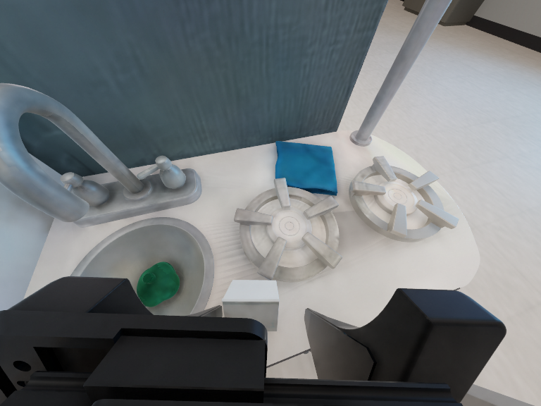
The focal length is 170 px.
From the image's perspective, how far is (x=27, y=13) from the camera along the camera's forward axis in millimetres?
151

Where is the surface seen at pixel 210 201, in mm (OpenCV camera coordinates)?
(-89, -3, 256)

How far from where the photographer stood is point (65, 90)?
0.200 m

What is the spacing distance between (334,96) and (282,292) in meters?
0.309

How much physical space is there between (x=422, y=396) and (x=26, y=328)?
0.255ft

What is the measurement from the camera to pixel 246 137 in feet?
1.034

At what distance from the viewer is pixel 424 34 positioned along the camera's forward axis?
0.200 m

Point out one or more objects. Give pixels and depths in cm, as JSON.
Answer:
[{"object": "spout", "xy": [12, 167], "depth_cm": 9.9}, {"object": "green pepper", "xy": [160, 279], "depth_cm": 22.4}, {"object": "blue cloth", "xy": [292, 159], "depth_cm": 29.4}, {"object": "tap handle", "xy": [177, 180], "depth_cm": 23.4}]

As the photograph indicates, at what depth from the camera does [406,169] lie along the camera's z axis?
302 mm

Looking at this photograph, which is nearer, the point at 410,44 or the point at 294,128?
the point at 410,44

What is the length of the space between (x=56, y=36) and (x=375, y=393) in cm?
32.5

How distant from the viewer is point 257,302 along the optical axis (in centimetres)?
11.8

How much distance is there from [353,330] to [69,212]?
193 mm

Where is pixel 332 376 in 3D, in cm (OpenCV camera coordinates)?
(3.1, 8.8, 8.8)

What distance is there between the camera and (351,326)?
0.088m

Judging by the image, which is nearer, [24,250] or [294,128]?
[24,250]

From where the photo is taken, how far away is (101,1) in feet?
0.510
